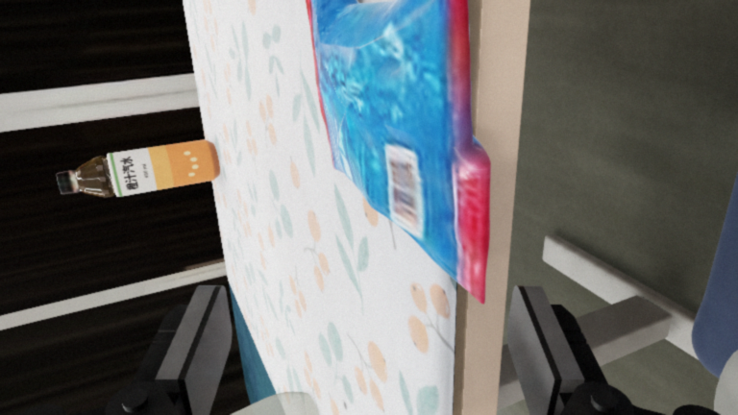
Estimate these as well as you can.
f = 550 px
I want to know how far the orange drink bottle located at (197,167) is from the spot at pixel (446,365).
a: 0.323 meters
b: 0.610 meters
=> b
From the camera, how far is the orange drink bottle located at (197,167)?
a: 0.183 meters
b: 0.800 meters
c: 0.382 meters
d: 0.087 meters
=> b
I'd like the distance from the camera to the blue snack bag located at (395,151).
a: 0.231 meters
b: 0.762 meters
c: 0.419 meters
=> a
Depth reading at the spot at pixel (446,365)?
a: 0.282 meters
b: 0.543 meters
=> a
